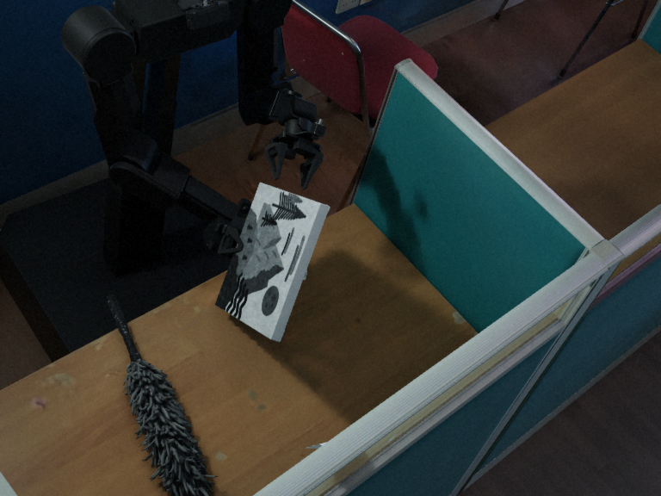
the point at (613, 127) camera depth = 10.5 feet
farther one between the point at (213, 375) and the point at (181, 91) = the point at (181, 91)
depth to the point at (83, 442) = 7.5 feet
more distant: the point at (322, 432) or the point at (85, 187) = the point at (85, 187)
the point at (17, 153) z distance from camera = 10.6 feet
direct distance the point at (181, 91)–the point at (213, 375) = 4.6 feet
